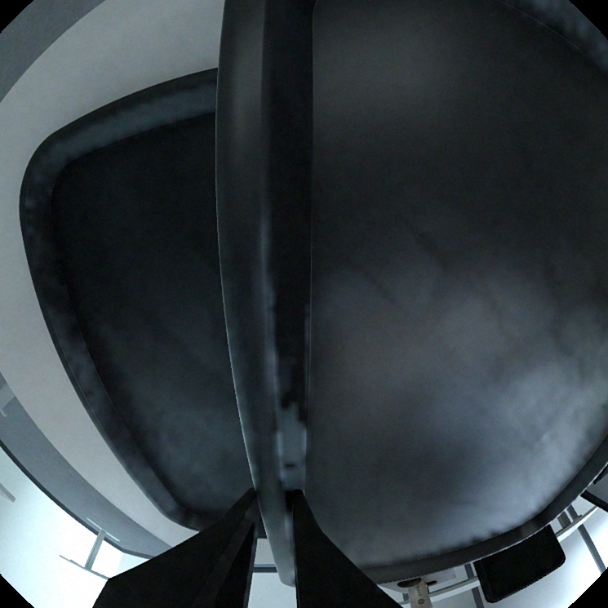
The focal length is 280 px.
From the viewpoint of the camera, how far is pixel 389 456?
0.100 m

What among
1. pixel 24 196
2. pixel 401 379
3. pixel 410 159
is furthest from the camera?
pixel 24 196

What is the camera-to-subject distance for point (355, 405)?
8.8 centimetres

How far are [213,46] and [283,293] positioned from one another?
15.1 cm

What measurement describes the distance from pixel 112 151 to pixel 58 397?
9.55 inches

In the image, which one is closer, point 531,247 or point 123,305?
point 531,247

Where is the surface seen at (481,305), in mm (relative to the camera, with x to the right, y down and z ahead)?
(55, 1, 75)

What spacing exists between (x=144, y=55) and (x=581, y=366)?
29.1cm

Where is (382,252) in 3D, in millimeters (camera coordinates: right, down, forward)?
(20, -13, 69)

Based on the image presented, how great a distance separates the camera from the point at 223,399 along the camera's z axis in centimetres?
17.9

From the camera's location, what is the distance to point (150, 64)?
0.101 meters

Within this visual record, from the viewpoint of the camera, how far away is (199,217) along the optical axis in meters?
0.135

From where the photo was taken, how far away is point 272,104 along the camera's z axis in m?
0.043

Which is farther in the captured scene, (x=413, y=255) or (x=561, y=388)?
(x=561, y=388)

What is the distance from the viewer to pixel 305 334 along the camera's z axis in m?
0.076

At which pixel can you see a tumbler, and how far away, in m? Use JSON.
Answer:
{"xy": [417, 596], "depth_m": 0.573}

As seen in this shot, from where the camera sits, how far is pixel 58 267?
14.0 centimetres

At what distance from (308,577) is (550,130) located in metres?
0.140
